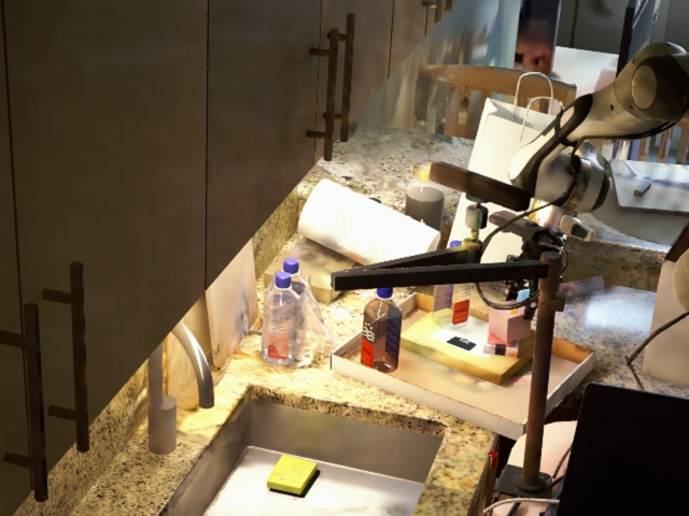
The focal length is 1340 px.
**Question:** What is the depth value of the white paper towel roll at (366, 237) (meters)?
**Answer:** 2.80 m

**Question:** What's nearer the camera in this picture, the beige box lid at (479, 402) or the spot at pixel (624, 288)?
**Answer:** the beige box lid at (479, 402)

**Question:** Let me know whether the spot at pixel (227, 312) is farther from the camera than 1 m.
**Answer:** yep

